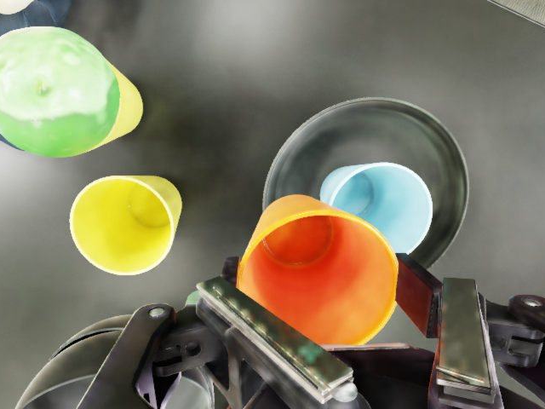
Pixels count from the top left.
[request] Pixel (0, 56) and the yellow cup at (103, 223): which of them is farther from the lens? Use a full sentence.
[reply] Of pixel (0, 56) and the yellow cup at (103, 223), the more remote from the camera is the yellow cup at (103, 223).
[request] Please report the distance between the lens and the green sphere at (25, 79). Use m. Use a full sentence.
[reply] The distance between the camera and the green sphere at (25, 79) comes out to 0.168 m.
[request] I wonder if pixel (97, 1) is further away from the camera than pixel (71, 303).
[reply] no
[request] Which of pixel (113, 31) and pixel (165, 361) is the camera farther from? Use a full sentence.
[reply] Of pixel (113, 31) and pixel (165, 361), the camera is farther from pixel (113, 31).
[request] Which of these is closer to the viewer: pixel (4, 62) or pixel (417, 363)? Use a full sentence.
[reply] Between pixel (4, 62) and pixel (417, 363), the one more in the foreground is pixel (417, 363).
[request] Measure how far the yellow cup at (103, 223) and the green sphere at (25, 79) are from each other. Use m. Use a full sentence.
[reply] The actual distance between the yellow cup at (103, 223) and the green sphere at (25, 79) is close to 0.133 m.
